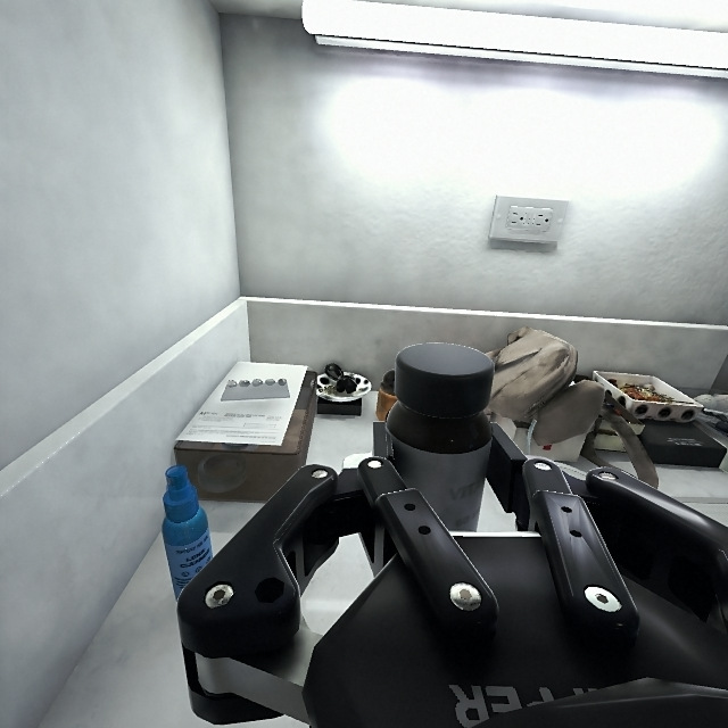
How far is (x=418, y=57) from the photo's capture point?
0.485 metres

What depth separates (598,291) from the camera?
612 millimetres

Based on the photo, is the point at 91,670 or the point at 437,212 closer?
the point at 91,670

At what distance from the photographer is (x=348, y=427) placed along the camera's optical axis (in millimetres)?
545

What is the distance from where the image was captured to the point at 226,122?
51.2 centimetres

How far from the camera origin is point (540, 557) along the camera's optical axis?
86mm

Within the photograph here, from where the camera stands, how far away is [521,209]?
554 millimetres

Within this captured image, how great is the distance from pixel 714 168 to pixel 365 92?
52.6 centimetres

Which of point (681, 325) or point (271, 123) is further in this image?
point (681, 325)

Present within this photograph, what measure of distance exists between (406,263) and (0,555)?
0.546m

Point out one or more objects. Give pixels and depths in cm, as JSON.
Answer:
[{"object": "taupe bag", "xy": [532, 382], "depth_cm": 43.3}, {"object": "polka dot tray", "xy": [651, 412], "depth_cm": 54.2}]

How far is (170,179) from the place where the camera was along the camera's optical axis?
1.216 ft

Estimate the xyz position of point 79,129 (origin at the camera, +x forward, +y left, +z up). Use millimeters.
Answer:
(250, 196, 161)

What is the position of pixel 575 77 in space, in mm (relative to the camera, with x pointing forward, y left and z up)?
(494, -287, 389)

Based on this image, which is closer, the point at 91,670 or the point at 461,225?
the point at 91,670

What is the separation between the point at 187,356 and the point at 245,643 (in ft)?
1.207

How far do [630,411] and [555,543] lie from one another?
0.583 m

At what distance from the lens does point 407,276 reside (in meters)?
0.601
